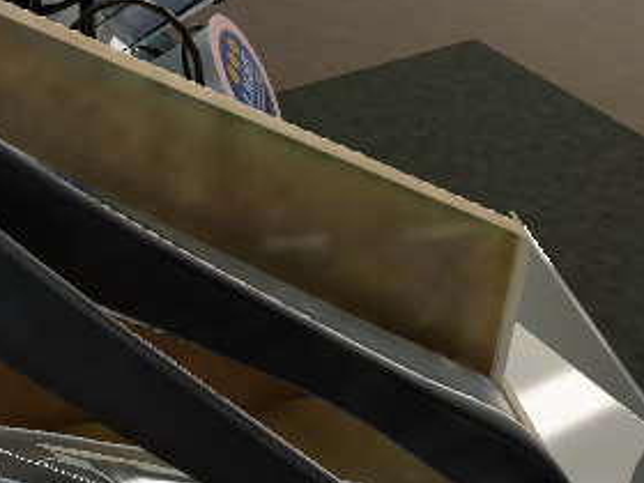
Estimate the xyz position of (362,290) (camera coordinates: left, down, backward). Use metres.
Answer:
(-0.010, 0.012, -0.323)

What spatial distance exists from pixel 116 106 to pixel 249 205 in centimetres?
4.1

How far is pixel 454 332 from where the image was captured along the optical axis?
1.113 ft

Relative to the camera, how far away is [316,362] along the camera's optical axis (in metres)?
0.244

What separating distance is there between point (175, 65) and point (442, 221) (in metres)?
0.142

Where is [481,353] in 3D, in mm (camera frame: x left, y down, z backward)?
(-41, 29, -346)

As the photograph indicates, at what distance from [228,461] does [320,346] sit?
0.052m

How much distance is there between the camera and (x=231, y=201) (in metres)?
0.297

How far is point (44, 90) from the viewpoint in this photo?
268 millimetres

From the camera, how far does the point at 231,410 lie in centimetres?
19.5

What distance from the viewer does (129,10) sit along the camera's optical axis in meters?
0.445

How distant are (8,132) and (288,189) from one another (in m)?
0.065

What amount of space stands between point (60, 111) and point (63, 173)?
13mm

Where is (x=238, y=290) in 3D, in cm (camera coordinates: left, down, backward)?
(1.5, 0.9, -23.1)

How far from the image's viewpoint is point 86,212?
0.207 m

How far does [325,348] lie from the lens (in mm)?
245

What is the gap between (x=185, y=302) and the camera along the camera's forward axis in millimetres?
224
